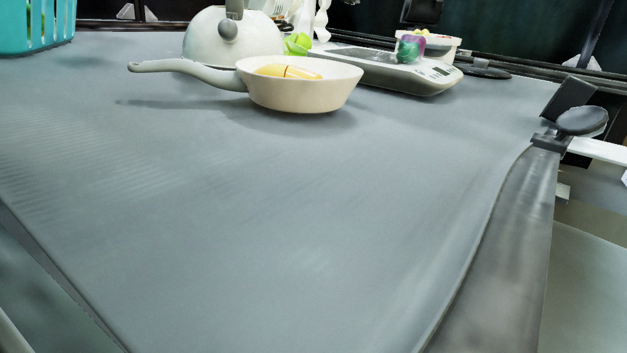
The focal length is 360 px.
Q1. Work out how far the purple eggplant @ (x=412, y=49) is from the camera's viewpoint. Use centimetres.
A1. 43.4

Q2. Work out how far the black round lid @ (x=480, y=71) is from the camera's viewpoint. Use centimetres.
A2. 63.6

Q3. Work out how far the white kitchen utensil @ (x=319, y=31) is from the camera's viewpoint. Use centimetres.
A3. 70.2

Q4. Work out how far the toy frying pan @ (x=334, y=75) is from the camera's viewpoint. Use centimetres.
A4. 36.8

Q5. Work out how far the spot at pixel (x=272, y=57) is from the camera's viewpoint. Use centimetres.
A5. 37.1

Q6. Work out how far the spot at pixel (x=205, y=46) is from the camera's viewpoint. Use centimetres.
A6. 38.4

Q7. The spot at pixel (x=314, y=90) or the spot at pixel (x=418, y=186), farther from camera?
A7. spot at pixel (x=314, y=90)

